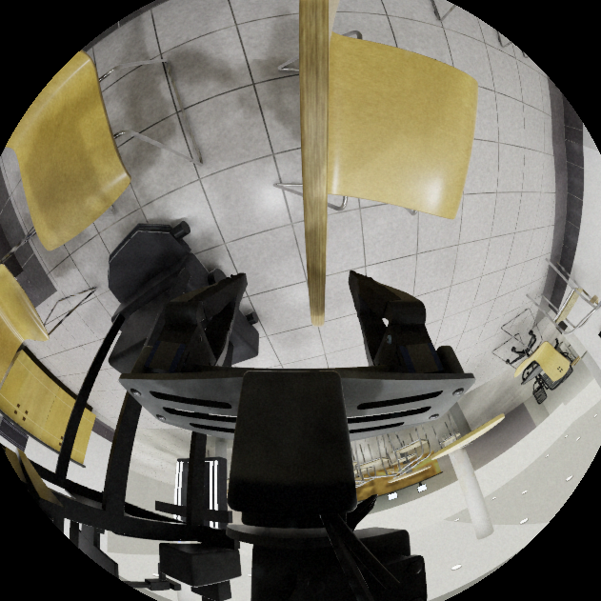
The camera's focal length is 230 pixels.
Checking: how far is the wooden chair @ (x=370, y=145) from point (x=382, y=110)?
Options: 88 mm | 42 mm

88 mm

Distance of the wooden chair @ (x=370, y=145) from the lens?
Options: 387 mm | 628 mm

387 mm

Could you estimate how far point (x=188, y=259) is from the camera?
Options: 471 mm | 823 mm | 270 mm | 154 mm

823 mm

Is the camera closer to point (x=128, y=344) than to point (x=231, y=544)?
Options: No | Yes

No

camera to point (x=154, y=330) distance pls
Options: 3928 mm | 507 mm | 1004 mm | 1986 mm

507 mm

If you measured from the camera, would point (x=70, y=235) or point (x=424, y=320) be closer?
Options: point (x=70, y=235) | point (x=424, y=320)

point (x=424, y=320)

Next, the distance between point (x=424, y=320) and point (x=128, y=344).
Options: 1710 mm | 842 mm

842 mm

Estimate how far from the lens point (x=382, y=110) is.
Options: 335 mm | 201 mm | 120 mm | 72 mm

335 mm

